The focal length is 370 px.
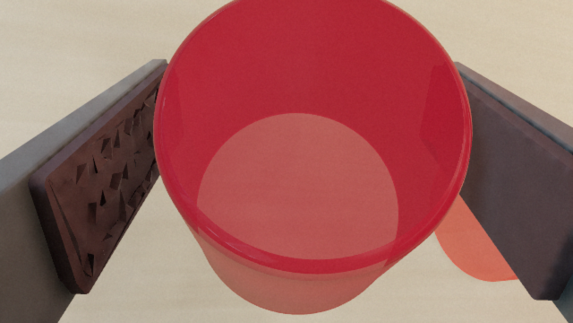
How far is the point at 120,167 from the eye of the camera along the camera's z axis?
61mm

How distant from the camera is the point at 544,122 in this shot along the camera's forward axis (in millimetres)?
56

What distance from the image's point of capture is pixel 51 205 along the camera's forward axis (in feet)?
0.144

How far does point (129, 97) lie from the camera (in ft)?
0.221

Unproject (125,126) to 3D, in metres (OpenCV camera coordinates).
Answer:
(-0.028, -0.006, 0.063)

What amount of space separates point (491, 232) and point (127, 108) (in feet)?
0.217

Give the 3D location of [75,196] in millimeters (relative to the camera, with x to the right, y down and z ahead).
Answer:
(-28, 5, 49)

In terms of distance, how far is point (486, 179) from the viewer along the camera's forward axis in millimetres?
64

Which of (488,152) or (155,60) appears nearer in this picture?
(488,152)

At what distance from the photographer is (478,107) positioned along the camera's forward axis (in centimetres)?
6.7

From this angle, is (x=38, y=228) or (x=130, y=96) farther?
(x=130, y=96)

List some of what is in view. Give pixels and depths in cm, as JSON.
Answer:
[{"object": "dark red plastic cup", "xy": [371, 102], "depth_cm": 6.3}]

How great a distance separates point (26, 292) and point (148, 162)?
0.113 ft

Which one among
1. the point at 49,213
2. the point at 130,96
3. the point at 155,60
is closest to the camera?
the point at 49,213

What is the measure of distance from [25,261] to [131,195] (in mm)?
24

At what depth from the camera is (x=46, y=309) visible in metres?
0.046

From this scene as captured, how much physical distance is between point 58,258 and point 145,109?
0.105 feet

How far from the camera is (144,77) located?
7.7 cm
